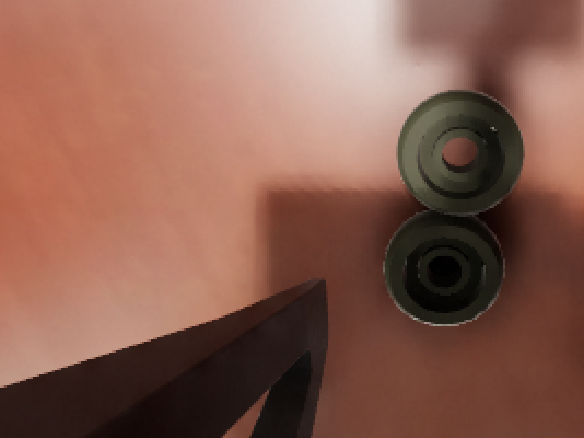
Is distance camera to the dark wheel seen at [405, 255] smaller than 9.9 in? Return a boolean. True
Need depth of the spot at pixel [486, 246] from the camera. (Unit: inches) 4.3
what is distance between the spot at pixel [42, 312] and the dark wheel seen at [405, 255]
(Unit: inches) 3.7
